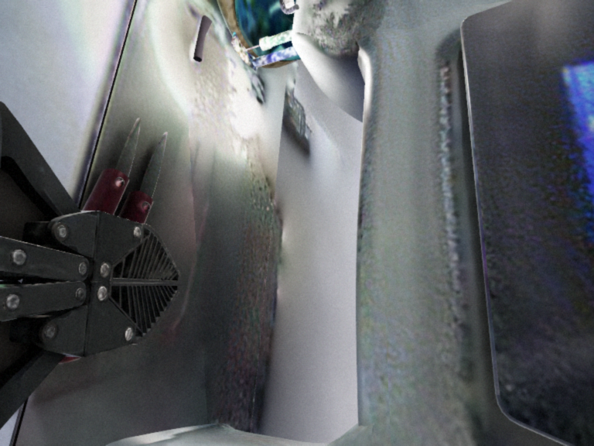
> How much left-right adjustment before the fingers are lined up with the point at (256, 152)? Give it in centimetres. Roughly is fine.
right 2 cm
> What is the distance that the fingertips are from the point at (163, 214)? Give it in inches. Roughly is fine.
2 in
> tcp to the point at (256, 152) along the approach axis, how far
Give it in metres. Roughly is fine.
0.12 m
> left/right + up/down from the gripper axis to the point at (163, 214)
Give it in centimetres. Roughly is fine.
left 1 cm / up 5 cm
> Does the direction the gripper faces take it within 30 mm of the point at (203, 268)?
yes
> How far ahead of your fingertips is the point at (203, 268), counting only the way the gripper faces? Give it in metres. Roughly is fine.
0.06 m
